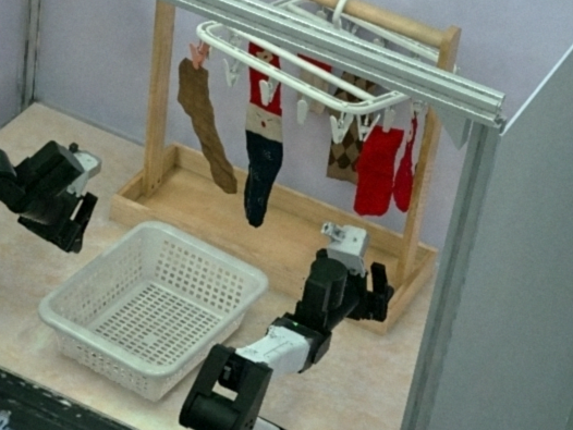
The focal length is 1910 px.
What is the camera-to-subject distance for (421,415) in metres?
2.35

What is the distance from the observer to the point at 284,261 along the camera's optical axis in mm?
3470

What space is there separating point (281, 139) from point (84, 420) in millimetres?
553

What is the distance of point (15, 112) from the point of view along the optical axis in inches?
150.57

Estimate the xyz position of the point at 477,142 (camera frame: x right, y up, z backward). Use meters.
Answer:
(0.212, 0.081, -2.116)

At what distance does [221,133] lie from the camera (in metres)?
3.66

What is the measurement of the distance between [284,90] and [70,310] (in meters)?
0.64

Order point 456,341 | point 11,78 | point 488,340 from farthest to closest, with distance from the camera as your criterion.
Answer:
point 11,78 → point 488,340 → point 456,341

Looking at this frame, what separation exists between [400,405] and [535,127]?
1.03m

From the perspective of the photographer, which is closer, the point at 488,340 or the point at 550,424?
the point at 488,340

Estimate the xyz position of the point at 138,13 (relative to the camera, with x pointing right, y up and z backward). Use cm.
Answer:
(-27.8, 38.0, -360.7)

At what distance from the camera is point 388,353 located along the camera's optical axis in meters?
3.31

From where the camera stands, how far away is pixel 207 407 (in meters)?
2.63

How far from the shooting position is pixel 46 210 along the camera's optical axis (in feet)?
9.95

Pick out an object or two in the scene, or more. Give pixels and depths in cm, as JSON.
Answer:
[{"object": "navy sock", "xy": [259, 172], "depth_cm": 312.9}, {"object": "white clip hanger", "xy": [283, 77], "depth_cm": 302.0}, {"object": "white plastic basket", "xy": [147, 235], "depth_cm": 333.7}, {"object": "brown sock", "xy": [220, 168], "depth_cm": 318.7}, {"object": "red sock", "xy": [381, 155], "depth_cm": 314.7}]

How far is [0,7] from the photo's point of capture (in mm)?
3627

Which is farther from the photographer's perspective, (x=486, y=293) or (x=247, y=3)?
(x=486, y=293)

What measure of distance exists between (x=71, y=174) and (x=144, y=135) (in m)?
0.76
